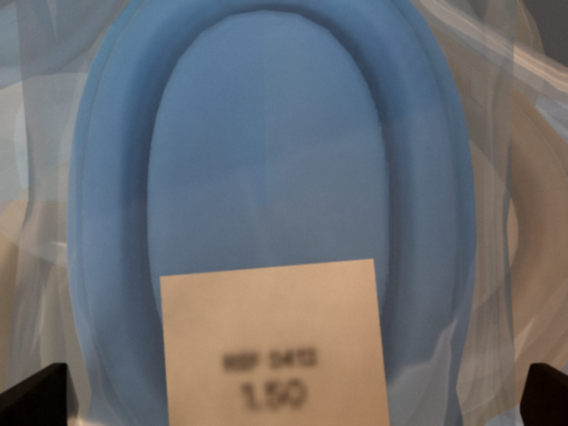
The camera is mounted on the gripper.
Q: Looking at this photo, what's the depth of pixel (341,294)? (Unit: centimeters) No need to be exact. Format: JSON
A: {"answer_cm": 10}
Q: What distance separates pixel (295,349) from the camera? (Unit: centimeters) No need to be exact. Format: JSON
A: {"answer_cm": 10}
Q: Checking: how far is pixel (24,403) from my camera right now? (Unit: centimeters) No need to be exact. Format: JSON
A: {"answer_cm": 9}
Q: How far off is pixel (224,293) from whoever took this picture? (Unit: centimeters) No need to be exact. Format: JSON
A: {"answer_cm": 11}
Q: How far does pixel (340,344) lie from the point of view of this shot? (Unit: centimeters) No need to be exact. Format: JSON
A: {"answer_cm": 10}
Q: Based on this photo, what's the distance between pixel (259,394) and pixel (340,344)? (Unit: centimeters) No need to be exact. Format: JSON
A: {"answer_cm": 2}
